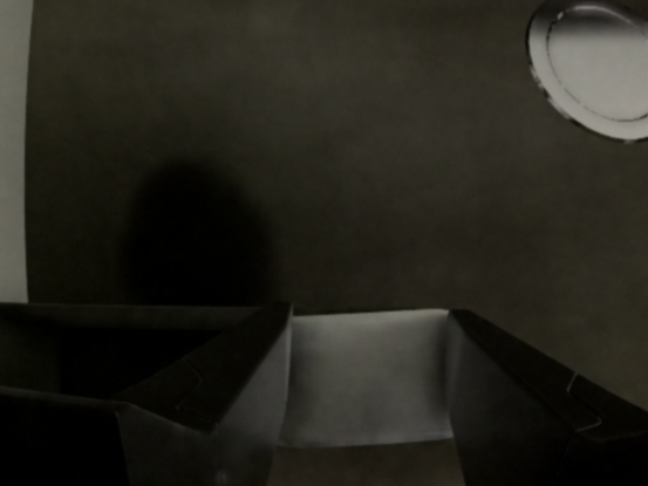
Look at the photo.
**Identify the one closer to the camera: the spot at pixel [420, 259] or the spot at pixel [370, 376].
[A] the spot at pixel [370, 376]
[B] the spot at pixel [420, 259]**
[A] the spot at pixel [370, 376]

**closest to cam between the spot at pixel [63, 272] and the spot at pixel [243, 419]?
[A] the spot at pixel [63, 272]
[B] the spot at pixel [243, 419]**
[B] the spot at pixel [243, 419]

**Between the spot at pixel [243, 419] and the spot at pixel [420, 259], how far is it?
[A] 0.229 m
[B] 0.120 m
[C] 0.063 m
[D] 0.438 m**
[A] 0.229 m

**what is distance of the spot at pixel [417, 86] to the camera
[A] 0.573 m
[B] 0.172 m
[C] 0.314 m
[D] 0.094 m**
[C] 0.314 m

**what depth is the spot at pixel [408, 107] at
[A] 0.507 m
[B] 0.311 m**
[B] 0.311 m

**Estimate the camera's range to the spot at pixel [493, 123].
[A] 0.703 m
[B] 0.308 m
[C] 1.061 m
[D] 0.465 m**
[B] 0.308 m

